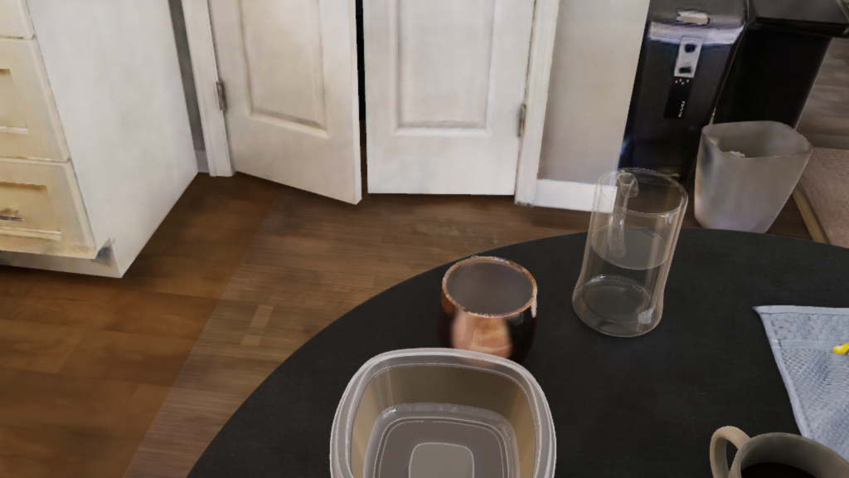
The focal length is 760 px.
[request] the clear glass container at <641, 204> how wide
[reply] around 8.4 cm
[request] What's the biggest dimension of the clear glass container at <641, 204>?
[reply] around 17.2 cm
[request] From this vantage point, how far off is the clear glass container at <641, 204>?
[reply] around 78.2 cm
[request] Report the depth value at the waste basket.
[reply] around 204.3 cm
